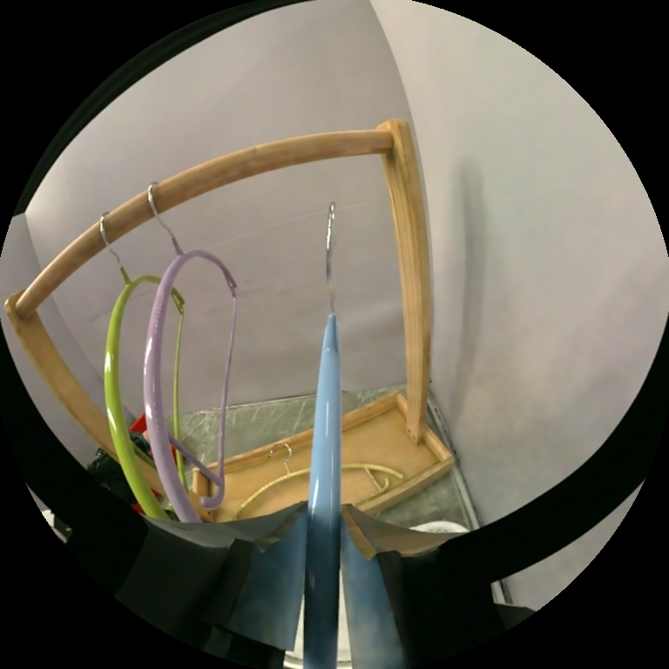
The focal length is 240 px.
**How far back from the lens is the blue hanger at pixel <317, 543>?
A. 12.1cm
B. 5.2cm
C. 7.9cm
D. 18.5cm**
B.

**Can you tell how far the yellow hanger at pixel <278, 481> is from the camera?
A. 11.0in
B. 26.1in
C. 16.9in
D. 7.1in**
C.

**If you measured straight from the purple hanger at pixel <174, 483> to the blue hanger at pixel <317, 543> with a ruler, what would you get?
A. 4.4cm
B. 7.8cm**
B.

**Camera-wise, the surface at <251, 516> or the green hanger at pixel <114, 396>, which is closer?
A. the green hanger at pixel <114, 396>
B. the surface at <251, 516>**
A.

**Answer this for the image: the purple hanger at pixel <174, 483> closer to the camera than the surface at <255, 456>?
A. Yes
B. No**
A.

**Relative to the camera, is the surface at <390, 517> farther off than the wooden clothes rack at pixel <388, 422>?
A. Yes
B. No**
B.

